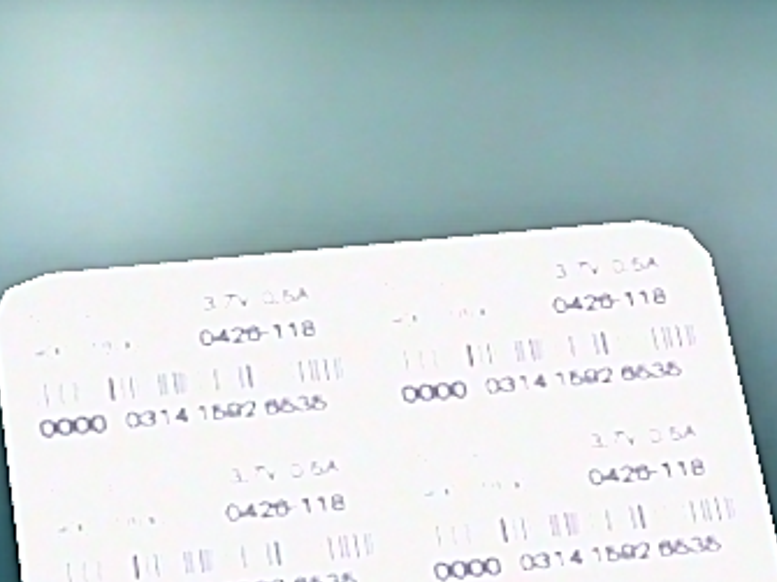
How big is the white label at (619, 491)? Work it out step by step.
Physical span ≈ 4.5 cm
Opposite edges: (404, 514), (746, 479)
Span in the image = √((746 − 404)² + (514 − 479)²) = 344 px
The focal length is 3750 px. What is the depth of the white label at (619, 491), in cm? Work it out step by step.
Depth = focal length × physical span ÷ span in the image = 3750 × 4.5 ÷ 344 = 49.1 cm
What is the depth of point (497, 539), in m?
0.477
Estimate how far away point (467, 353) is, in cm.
49.1
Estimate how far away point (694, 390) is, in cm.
49.1
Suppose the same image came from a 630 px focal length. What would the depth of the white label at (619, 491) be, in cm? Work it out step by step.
Depth = focal length × physical span ÷ span in the image = 630 × 4.5 ÷ 344 = 8.2 cm
